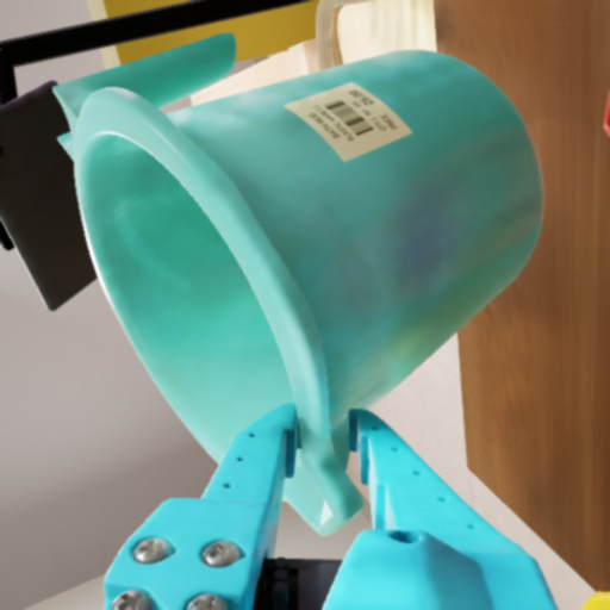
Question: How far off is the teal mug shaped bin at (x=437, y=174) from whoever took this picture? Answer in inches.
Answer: 7.4in

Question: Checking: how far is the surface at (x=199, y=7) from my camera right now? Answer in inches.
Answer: 21.9in

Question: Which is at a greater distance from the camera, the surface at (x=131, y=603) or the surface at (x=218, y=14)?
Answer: the surface at (x=218, y=14)

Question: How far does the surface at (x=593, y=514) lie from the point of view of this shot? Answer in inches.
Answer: 20.7in

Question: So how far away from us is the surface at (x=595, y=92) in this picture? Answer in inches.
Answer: 15.5in

